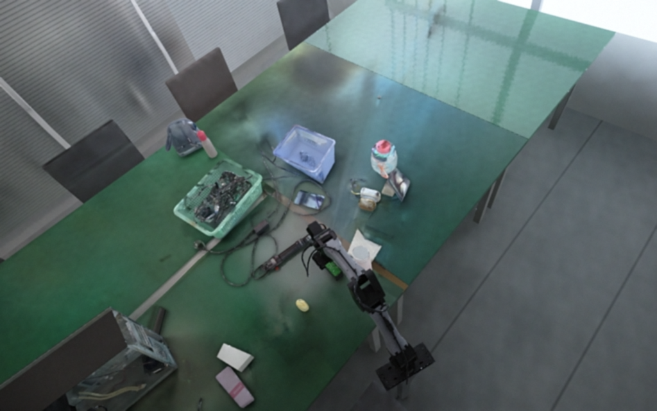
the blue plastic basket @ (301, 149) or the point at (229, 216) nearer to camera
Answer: The point at (229, 216).
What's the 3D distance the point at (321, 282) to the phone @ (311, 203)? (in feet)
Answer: 1.3 feet.
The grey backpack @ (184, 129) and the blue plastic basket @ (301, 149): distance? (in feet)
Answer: 2.1 feet.
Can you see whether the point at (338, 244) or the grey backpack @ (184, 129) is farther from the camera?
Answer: The grey backpack @ (184, 129).
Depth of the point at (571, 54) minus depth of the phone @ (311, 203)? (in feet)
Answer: 1.0 feet.
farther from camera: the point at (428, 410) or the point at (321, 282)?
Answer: The point at (428, 410).
